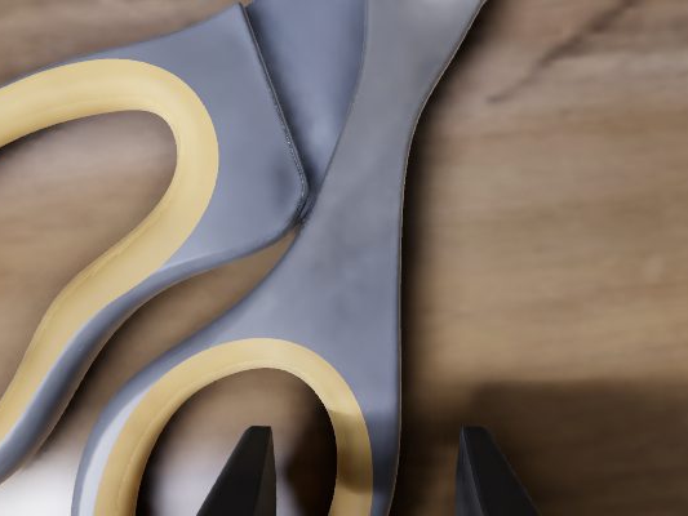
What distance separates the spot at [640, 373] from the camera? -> Relative to the camera, the spot at [640, 373] sits at a depth of 13.2 centimetres.
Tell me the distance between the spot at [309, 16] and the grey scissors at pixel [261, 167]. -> As the crow flies, the spot at [309, 16] to the grey scissors at pixel [261, 167] is 2.3 centimetres.
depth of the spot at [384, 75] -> The spot at [384, 75] is at a depth of 12.2 centimetres.
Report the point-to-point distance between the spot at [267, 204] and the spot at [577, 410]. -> The straight-line distance between the spot at [267, 204] and the spot at [577, 410] is 5.3 centimetres.
